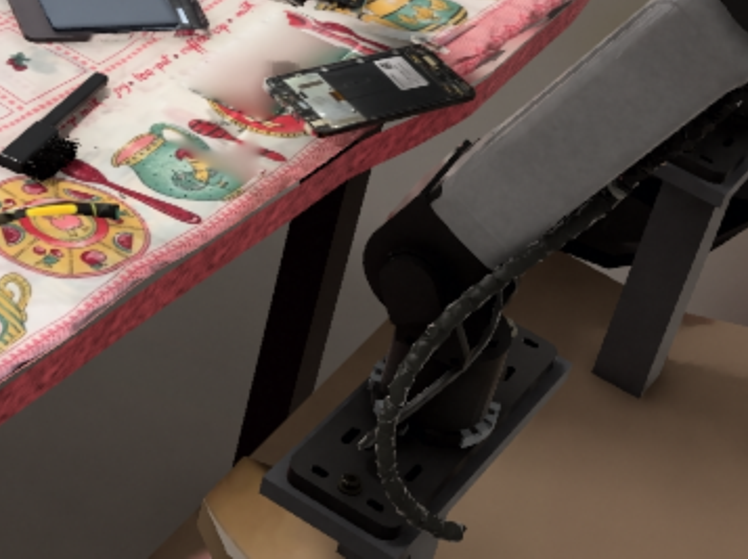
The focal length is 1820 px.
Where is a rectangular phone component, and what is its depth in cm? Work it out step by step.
Location: (86, 19)
Endpoints: (10, 8), (198, 1)
Apparent size = sqrt((198 - 10)^2 + (8 - 1)^2) = 188 px
Real size: about 14.4 cm
Depth = focal length * real size / apparent size = 1820 * 14.4 / 188 = 139.4 cm
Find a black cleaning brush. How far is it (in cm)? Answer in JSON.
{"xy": [32, 158], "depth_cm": 115.7}
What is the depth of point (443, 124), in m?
1.375
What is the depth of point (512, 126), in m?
0.894
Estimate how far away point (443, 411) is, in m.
0.979
